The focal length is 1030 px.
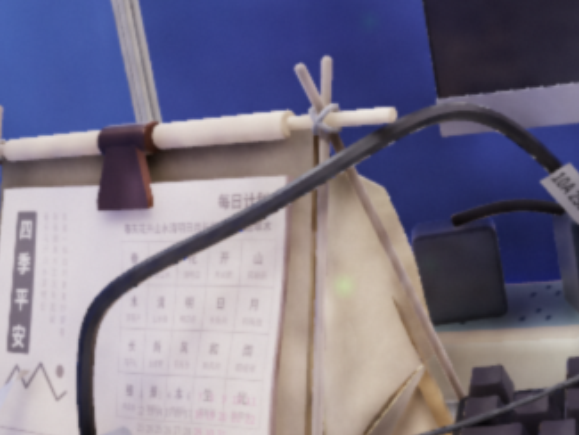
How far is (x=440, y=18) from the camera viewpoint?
403 mm

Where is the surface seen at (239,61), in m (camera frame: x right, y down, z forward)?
(-0.031, -0.096, 0.623)

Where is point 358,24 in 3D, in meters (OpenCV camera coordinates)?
(0.040, -0.112, 0.586)

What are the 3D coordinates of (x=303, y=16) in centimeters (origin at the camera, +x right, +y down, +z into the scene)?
(0.8, -11.9, 59.9)

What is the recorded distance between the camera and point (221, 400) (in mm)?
376

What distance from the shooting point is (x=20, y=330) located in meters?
0.46

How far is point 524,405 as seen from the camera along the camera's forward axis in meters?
0.38

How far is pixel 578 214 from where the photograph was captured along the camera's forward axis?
0.42m

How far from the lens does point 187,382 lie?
387 mm

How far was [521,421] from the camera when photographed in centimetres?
37.4

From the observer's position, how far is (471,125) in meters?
0.41

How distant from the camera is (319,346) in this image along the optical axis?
0.35m
